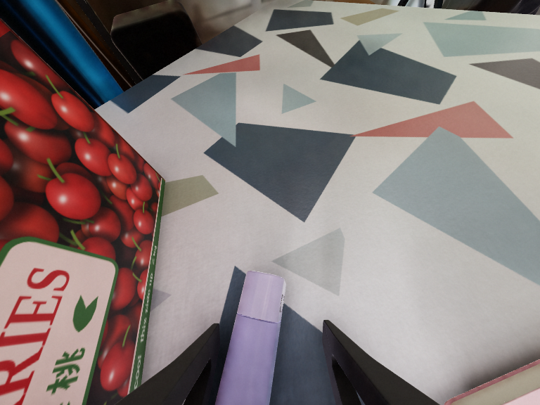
Operator: Which is closer to the camera if you compare the spot at pixel (136, 402) and the lavender tube at (240, 366)?
Robot: The spot at pixel (136, 402).
Operator: How far back from the lens is the spot at pixel (20, 236) in mm?
Robot: 70 mm.
Operator: Guess how far the spot at pixel (242, 389) is from the lens. [mm]
Robot: 73 mm.
Operator: Quick one: depth of the spot at pixel (49, 114) in mm?
Robot: 92 mm.
Operator: What is the depth value of the spot at pixel (157, 219) in mm?
Robot: 155 mm.
